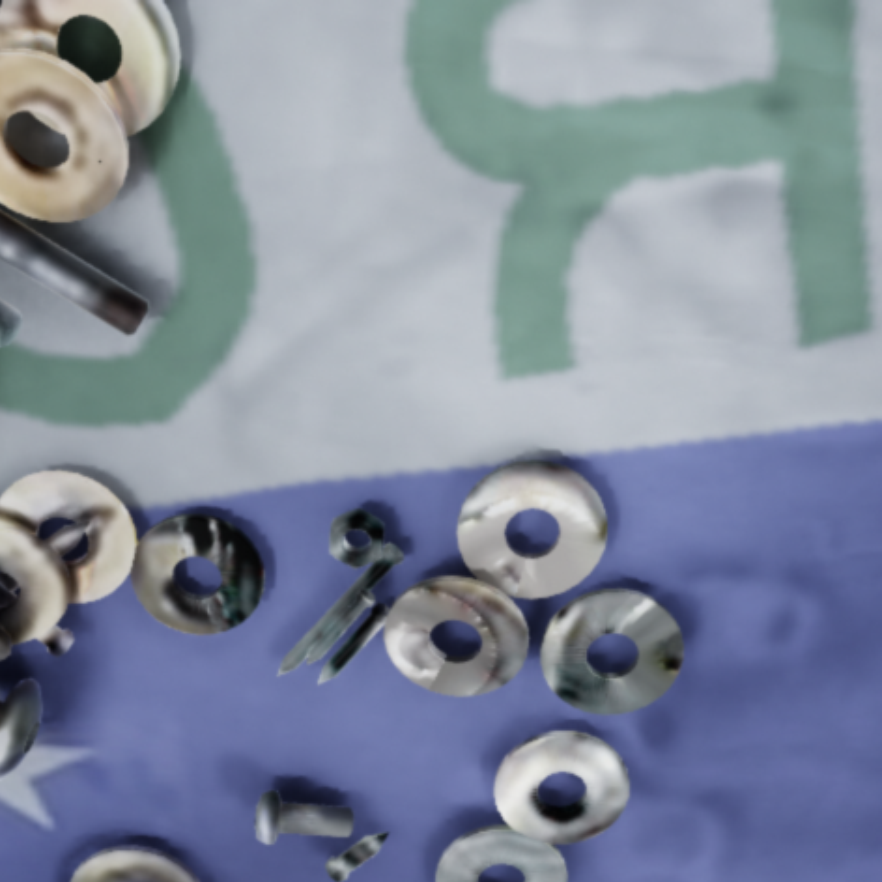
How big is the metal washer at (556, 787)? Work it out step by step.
Physical size: about 1.6 cm
Endpoints: (495, 787), (629, 787)
Apparent size = 629 - 495 = 134 px
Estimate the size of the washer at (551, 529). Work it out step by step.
Physical size: about 1.6 cm
Endpoints: (458, 529), (607, 529)
Apparent size = 607 - 458 = 149 px
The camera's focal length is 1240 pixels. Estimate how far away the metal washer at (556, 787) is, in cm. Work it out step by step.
Depth = focal length * physical size / apparent size = 1240 * 1.6 / 134 = 14.8 cm
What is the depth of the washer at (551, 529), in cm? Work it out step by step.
Depth = focal length * physical size / apparent size = 1240 * 1.6 / 149 = 13.3 cm
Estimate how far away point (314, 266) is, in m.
0.125
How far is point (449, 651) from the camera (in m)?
0.145
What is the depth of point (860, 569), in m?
0.141
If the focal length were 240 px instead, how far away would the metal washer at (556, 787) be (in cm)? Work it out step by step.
Depth = focal length * physical size / apparent size = 240 * 1.6 / 134 = 2.9 cm
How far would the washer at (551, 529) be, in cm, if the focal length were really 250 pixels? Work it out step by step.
Depth = focal length * physical size / apparent size = 250 * 1.6 / 149 = 2.7 cm
